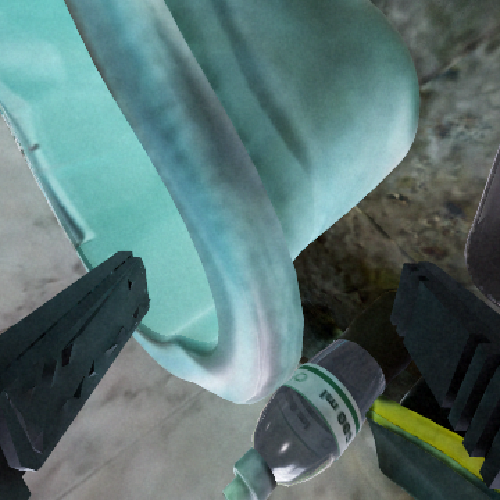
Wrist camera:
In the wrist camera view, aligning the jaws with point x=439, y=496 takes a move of 112 mm to the right and 194 mm down.
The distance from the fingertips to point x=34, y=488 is 380 mm.
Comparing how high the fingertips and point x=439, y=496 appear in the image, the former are higher.
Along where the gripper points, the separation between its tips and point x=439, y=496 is 51 mm.
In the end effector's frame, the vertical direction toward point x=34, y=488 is down.
